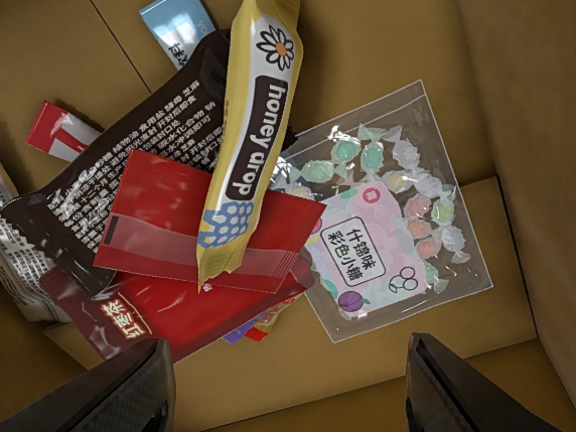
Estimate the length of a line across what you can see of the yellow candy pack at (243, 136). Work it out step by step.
Real size ≈ 2.1 cm
Opposite edges: (222, 133), (282, 143)
Apparent size = √((282 − 222)² + (143 − 133)²) = 61 px
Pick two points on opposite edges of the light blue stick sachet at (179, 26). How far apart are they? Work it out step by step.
Real size ≈ 2.2 cm
Opposite edges: (157, 41), (205, 11)
Apparent size = √((205 − 157)² + (41 − 11)²) = 57 px
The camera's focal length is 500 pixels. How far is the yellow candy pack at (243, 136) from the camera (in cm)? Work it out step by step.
Distance = focal length × real size / apparent size = 500 × 2.1 / 61 = 17.2 cm
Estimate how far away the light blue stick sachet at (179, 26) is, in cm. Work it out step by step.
Distance = focal length × real size / apparent size = 500 × 2.2 / 57 = 19.3 cm
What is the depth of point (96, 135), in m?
0.211
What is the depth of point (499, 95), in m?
0.174
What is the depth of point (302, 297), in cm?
27.2
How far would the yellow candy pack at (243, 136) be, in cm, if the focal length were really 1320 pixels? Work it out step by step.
Distance = focal length × real size / apparent size = 1320 × 2.1 / 61 = 45.4 cm
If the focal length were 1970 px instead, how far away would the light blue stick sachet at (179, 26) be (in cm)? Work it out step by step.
Distance = focal length × real size / apparent size = 1970 × 2.2 / 57 = 76.0 cm
